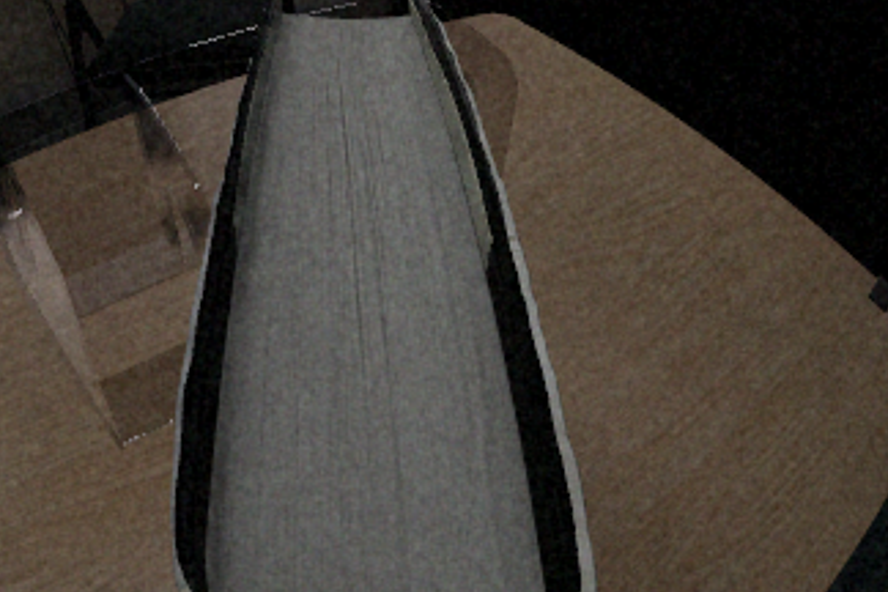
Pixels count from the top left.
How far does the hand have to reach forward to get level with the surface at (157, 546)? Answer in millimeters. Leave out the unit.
126

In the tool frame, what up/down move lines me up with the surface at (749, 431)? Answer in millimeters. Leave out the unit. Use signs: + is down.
99

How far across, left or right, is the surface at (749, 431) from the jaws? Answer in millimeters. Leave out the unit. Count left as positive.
-230

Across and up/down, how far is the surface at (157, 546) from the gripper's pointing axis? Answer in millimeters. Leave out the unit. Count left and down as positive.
[95, 123]

